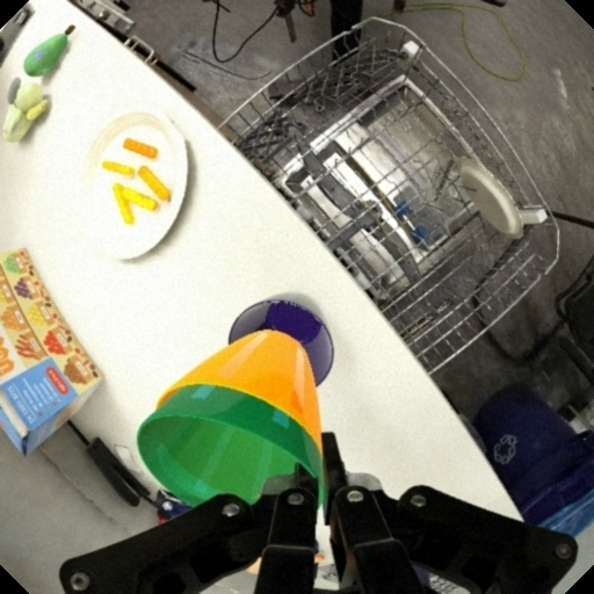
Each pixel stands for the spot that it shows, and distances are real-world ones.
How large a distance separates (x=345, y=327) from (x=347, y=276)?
0.05 metres

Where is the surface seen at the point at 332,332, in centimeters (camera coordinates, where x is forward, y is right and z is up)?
(26.7, 3.5, -3.5)

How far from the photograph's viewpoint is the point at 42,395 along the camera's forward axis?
0.23 m

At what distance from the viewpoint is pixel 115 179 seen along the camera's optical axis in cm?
25.5

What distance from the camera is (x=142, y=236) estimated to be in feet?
0.87

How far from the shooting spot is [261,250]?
0.26m

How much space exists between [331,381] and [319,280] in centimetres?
11.0

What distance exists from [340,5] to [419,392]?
823mm

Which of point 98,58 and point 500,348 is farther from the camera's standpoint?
point 500,348

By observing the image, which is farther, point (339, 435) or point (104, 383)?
point (104, 383)

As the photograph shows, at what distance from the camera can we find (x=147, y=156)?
0.766ft

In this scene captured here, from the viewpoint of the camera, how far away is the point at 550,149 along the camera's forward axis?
79.4 centimetres

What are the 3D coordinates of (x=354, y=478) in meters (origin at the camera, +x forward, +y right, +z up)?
(0.079, 0.020, -0.062)

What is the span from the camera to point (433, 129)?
2.408 ft

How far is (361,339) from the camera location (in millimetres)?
265

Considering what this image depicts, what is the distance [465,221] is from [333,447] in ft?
3.08

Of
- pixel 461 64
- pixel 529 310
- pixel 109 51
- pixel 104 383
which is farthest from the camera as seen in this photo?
pixel 529 310
